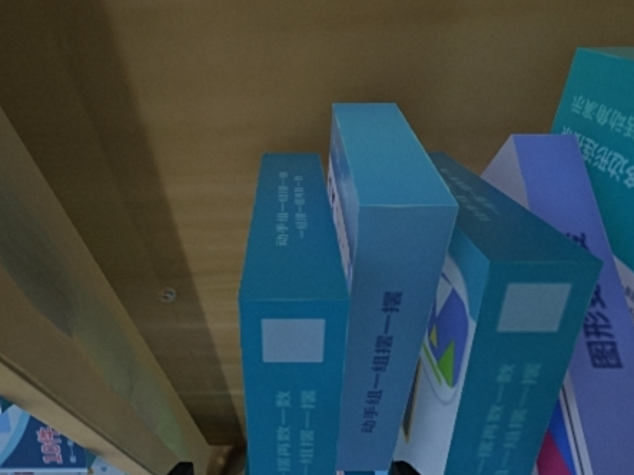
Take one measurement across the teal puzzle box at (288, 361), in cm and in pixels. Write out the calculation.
Physical size ≈ 2.6 cm
Edge pixels: (241, 361), (344, 361)
Size in the image = 344 - 241 = 103 px
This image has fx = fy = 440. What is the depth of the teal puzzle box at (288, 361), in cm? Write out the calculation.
Distance from the camera = focal length * physical size / size in the image = 440 * 2.6 / 103 = 11.1 cm
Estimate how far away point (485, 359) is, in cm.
11.2
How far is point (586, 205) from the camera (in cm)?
14.1
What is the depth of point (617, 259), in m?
0.136
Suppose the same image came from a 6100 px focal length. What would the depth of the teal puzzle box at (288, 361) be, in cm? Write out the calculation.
Distance from the camera = focal length * physical size / size in the image = 6100 * 2.6 / 103 = 154.0 cm
